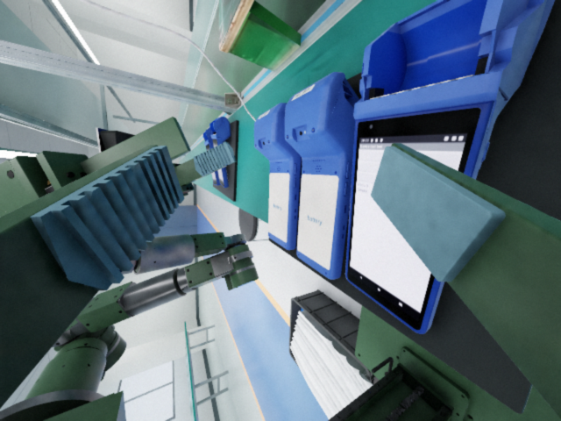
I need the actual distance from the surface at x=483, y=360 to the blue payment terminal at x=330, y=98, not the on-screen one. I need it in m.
approx 0.232 m
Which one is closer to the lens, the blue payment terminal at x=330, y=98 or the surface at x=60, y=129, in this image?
The closer one is the blue payment terminal at x=330, y=98.
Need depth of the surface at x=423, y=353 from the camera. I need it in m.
About 0.594 m from the camera.
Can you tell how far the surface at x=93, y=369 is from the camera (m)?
0.361 m, roughly.
